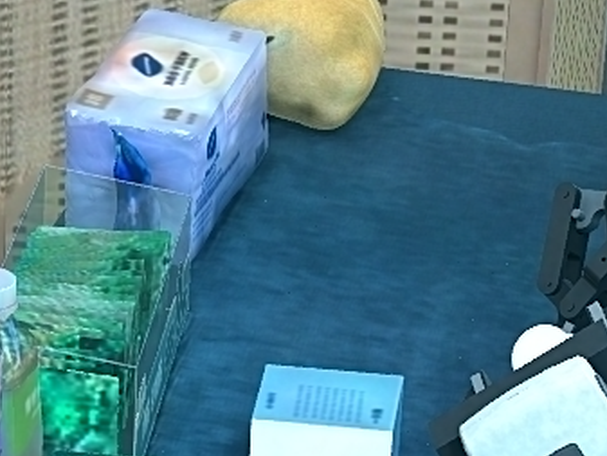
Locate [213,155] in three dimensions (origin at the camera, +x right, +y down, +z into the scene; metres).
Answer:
(-0.062, -0.050, 2.179)

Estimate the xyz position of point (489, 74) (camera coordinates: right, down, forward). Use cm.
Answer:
(16.0, -13.2, 269.9)

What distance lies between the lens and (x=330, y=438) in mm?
1862

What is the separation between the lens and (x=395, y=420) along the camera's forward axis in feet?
6.134

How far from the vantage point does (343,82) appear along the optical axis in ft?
7.655

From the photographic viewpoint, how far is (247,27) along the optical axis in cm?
236.3

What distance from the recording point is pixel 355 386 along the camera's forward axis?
190.2 centimetres

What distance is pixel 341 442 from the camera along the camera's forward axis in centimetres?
186.2

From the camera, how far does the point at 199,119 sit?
2.154 meters

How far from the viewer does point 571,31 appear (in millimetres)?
2891

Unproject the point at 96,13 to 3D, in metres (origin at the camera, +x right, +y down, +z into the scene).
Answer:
(-0.176, -0.182, 2.677)

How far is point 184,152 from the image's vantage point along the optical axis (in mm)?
2137
